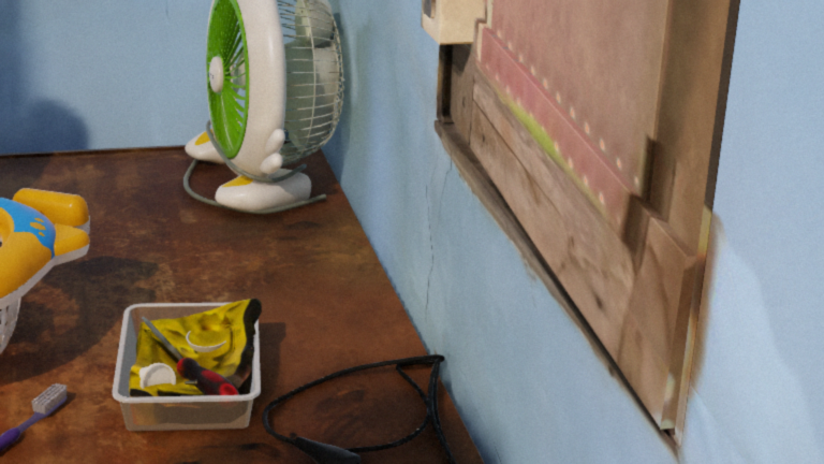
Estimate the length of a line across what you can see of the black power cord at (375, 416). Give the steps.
True span ~ 14.2 cm
Opposite edges: (265, 429), (437, 409)
Span in the image = sqrt((437 - 265)**2 + (429 - 409)**2) = 173 px
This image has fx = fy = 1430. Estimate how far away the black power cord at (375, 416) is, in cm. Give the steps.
Depth = focal length * true span / span in the image = 1430 * 14.2 / 173 = 117.4 cm
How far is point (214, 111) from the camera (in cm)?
161.7
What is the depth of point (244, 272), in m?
1.421
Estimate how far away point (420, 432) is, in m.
1.141
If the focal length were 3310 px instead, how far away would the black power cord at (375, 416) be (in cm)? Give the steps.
Depth = focal length * true span / span in the image = 3310 * 14.2 / 173 = 271.7 cm
